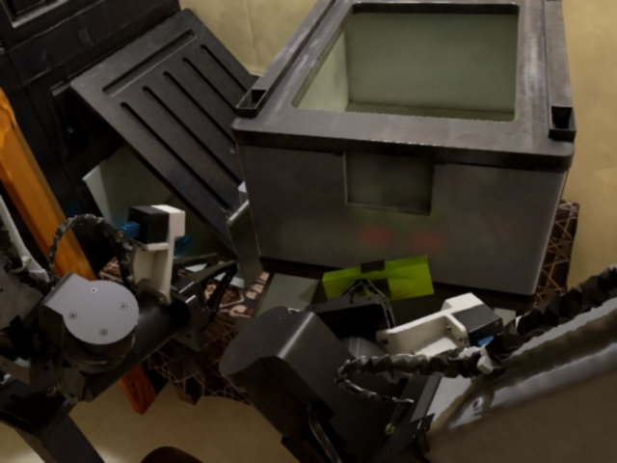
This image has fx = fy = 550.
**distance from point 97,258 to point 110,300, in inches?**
22.0 inches

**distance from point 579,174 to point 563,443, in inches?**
30.7 inches

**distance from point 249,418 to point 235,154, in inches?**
22.2 inches

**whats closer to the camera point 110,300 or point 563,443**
point 563,443

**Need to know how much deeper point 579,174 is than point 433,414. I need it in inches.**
24.8 inches

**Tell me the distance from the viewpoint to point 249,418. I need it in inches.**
45.8 inches

